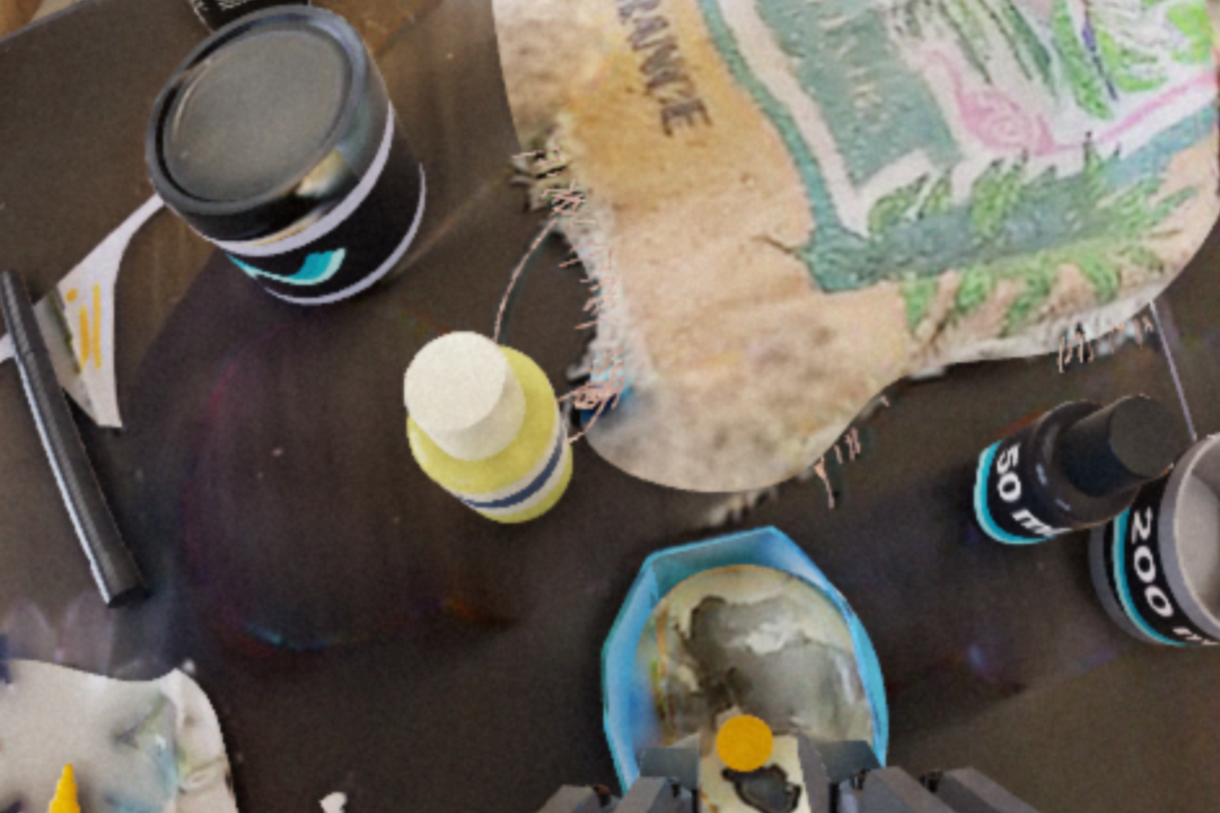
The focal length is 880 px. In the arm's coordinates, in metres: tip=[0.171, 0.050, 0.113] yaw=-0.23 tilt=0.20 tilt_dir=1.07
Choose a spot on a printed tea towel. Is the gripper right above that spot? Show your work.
Printed tea towel: pixel (845, 205)
Where the gripper would land: (740, 731)
Offset right in the picture ≈ 0.043 m
Offset up in the picture ≈ 0.168 m
Picture right, in the arm's axes = (cos(yaw), sin(yaw)) = (cos(-0.23), sin(-0.23)) = (0.974, -0.228)
Picture up, in the arm's axes = (-sin(yaw), cos(yaw)) = (0.228, 0.974)
Move = offset right × picture right + offset up × picture up = 0.043 × (0.974, -0.228) + 0.168 × (0.228, 0.974) = (0.080, 0.154) m
Goal = tip + move = (0.171, 0.050) + (0.080, 0.154) = (0.251, 0.204) m
Length of the move = √(0.080² + 0.154²) = 0.174 m
Lined up (within 0.02 m)? 0.174 ≥ 0.02, so no
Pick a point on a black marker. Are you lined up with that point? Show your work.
Black marker: pixel (102, 539)
Where the gripper would land: (740, 731)
Offset right in the picture ≈ -0.206 m
Offset up in the picture ≈ 0.054 m
Picture right, in the arm's axes = (cos(yaw), sin(yaw)) = (cos(-0.23), sin(-0.23)) = (0.974, -0.228)
Picture up, in the arm's axes = (-sin(yaw), cos(yaw)) = (0.228, 0.974)
Move = offset right × picture right + offset up × picture up = -0.206 × (0.974, -0.228) + 0.054 × (0.228, 0.974) = (-0.188, 0.100) m
Goal = tip + move = (0.171, 0.050) + (-0.188, 0.100) = (-0.017, 0.150) m
Length of the move = √((-0.188)² + 0.100²) = 0.213 m
Lined up (within 0.02 m)? 0.213 ≥ 0.02, so no
